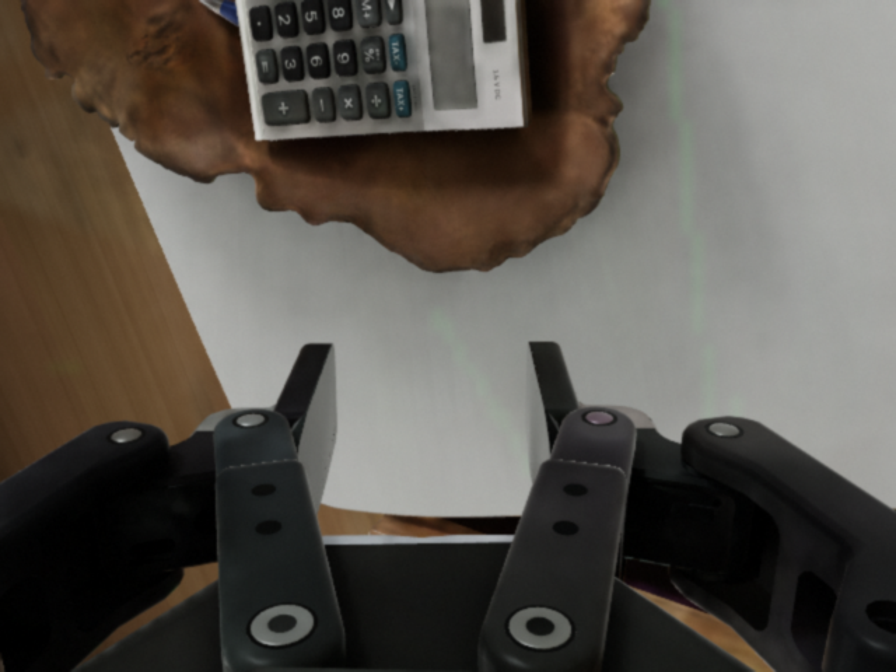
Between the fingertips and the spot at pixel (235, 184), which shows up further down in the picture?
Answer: the fingertips
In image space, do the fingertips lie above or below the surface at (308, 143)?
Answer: below
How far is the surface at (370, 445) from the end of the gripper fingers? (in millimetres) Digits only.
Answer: 327
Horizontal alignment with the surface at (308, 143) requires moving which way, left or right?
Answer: left
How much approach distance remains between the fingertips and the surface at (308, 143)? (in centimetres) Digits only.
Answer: 23.9
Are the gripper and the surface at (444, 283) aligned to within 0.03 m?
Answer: no
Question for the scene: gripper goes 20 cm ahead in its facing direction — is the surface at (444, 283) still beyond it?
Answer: yes
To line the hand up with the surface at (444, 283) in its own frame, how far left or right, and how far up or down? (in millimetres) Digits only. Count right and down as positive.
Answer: (2, 51)
